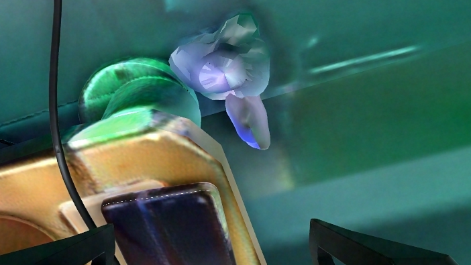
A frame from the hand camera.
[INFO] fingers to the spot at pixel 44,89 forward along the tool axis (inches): 4
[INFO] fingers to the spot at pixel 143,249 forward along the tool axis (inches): 2
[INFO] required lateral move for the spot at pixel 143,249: left
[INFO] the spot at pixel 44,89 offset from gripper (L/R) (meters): left 0.12
